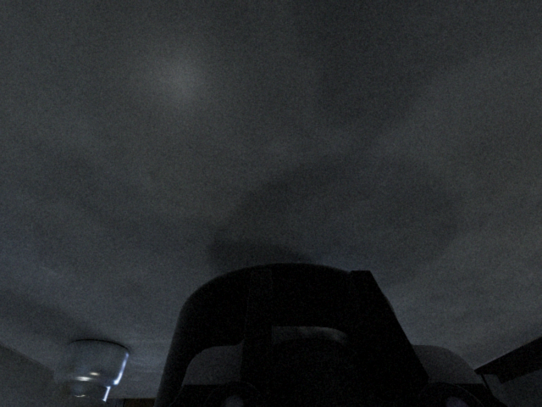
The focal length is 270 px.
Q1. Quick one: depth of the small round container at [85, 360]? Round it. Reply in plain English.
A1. The camera is separated from the small round container at [85, 360] by 34 cm.

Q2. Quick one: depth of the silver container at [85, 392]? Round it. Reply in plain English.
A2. The camera is separated from the silver container at [85, 392] by 33 cm.

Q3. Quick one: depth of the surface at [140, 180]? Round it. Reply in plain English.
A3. The camera is separated from the surface at [140, 180] by 17 cm.

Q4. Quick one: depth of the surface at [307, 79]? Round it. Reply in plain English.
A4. The camera is separated from the surface at [307, 79] by 13 cm.

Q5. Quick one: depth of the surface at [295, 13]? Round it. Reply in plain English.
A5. The camera is separated from the surface at [295, 13] by 11 cm.

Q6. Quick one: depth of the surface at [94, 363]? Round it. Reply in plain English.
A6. The camera is separated from the surface at [94, 363] by 34 cm.

